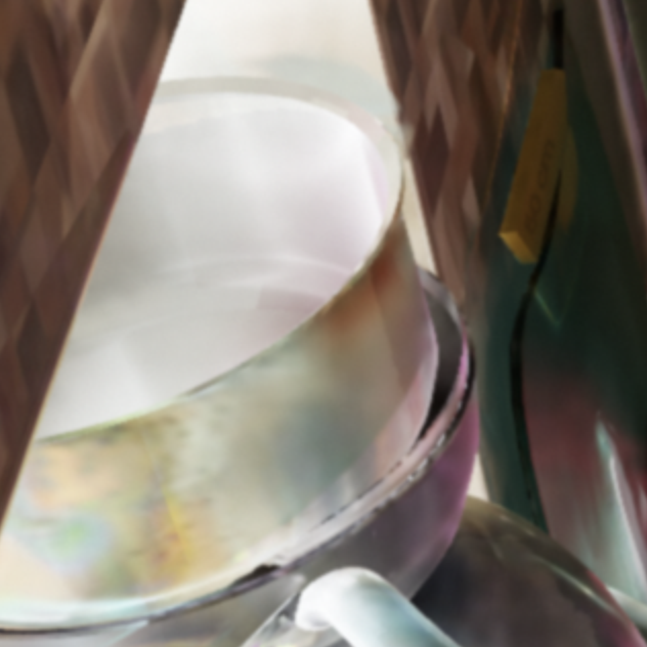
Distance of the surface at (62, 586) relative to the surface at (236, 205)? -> 0.22 m
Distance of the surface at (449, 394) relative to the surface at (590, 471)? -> 0.33 m
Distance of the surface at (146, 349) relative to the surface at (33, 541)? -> 0.20 m
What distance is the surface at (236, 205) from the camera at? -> 1.94 m.
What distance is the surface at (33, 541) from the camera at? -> Close to 1.76 m.
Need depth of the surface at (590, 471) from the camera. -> I'd say 2.17 m.
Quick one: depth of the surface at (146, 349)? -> Close to 1.94 m.
